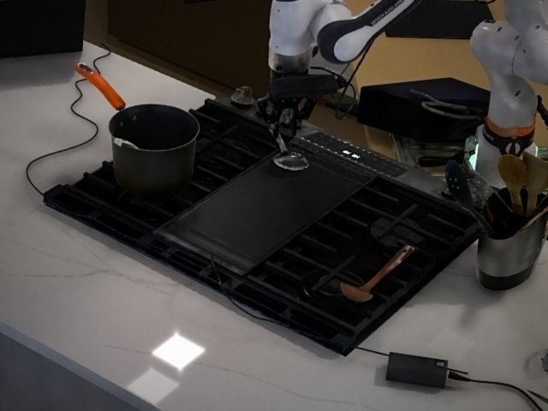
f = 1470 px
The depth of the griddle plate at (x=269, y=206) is 311 cm.
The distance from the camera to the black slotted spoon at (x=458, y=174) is 274 cm.
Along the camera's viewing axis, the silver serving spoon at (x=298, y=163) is 324 cm out.
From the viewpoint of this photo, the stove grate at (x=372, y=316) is 283 cm away.
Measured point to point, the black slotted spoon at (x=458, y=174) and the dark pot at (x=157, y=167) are 66 cm apart.
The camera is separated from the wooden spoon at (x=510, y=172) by 286 cm.
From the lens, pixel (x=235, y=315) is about 284 cm away.
